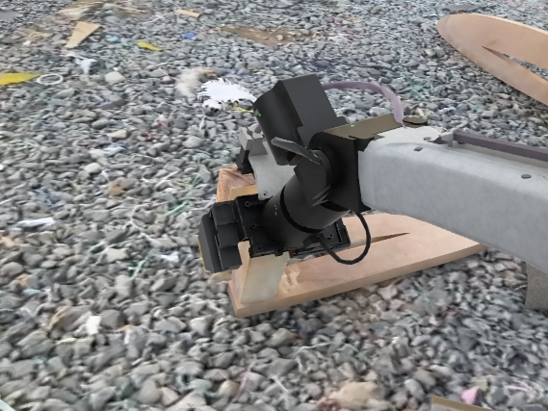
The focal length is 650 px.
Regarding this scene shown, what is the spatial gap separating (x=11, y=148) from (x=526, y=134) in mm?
851

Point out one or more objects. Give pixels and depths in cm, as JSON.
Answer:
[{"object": "white jagged-edged scrap", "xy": [214, 102], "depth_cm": 111.7}]

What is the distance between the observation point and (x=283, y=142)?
1.732 ft

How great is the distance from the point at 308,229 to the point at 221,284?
0.726 feet

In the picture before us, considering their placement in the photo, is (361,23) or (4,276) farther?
(361,23)

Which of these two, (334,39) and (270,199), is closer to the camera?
(270,199)

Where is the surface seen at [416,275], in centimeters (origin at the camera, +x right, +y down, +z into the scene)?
(17.9, 8.7, 82.7)

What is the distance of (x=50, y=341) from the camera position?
70.9 cm

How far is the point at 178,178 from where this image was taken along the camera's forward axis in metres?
0.95

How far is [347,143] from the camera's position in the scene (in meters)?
0.47

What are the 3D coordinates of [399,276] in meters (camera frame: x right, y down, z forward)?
(0.156, 0.088, 0.822)

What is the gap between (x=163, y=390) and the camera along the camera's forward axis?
0.67 metres

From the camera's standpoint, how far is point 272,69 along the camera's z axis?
4.152 ft

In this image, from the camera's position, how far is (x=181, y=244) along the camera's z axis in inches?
33.19

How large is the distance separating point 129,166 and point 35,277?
24.9 centimetres

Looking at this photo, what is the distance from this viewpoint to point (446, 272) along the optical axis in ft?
2.75

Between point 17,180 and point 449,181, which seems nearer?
point 449,181

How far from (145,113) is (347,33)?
0.57 meters
